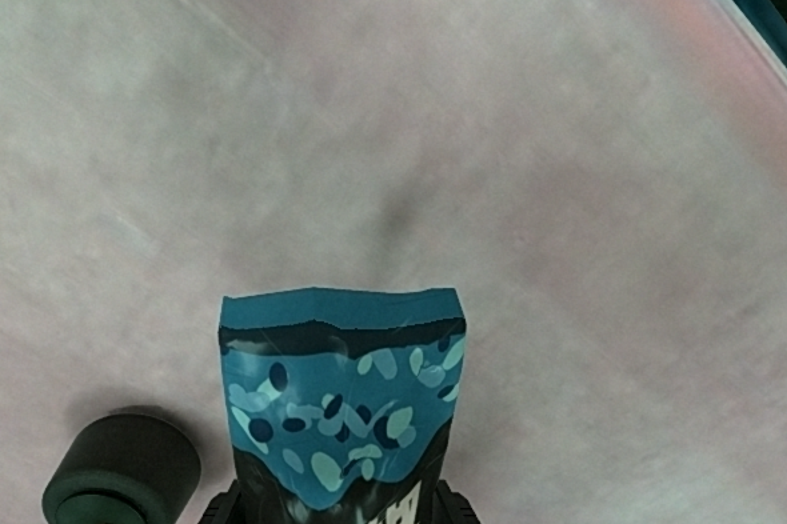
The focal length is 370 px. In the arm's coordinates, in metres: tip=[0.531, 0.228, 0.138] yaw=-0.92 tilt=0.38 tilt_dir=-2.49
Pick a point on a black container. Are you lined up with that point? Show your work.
Black container: at (143, 447)
Going straight down, the gripper lands at: (339, 358)
Offset right in the picture ≈ -0.135 m
Offset up in the picture ≈ -0.052 m
Picture right, in the arm's axes = (cos(yaw), sin(yaw)) = (cos(-0.92), sin(-0.92)) = (0.606, -0.796)
Picture up, in the arm's axes = (-sin(yaw), cos(yaw)) = (0.796, 0.606)
Move = offset right × picture right + offset up × picture up = -0.135 × (0.606, -0.796) + (-0.052) × (0.796, 0.606) = (-0.123, 0.076) m
Goal = tip + move = (0.531, 0.228) + (-0.123, 0.076) = (0.408, 0.304) m
Length of the move = √((-0.123)² + 0.076²) = 0.145 m
Lined up (within 0.02 m)? 0.145 ≥ 0.02, so no
